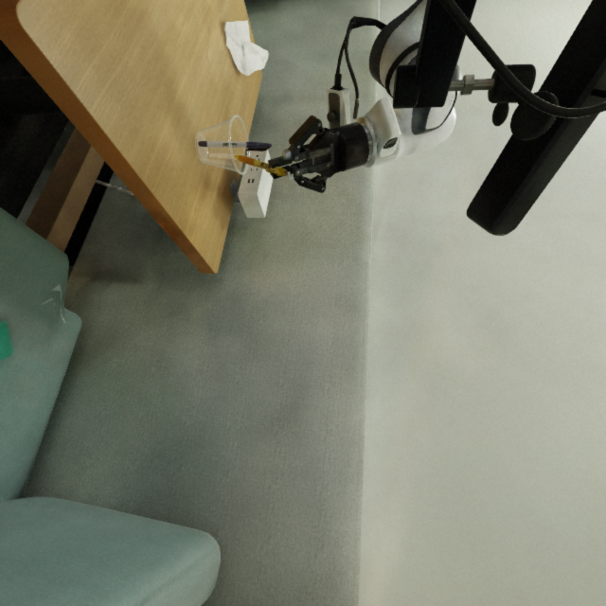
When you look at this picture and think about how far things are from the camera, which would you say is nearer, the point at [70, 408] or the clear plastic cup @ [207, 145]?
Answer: the clear plastic cup @ [207, 145]
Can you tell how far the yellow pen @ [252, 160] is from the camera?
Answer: around 61.7 centimetres
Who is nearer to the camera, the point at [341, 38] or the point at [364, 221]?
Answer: the point at [364, 221]
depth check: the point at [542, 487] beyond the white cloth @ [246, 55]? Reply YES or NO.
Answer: NO
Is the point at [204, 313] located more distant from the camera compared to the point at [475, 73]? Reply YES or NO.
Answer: NO
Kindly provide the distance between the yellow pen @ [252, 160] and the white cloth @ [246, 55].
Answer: around 38.1 centimetres
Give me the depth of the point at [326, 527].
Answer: around 60.3 centimetres
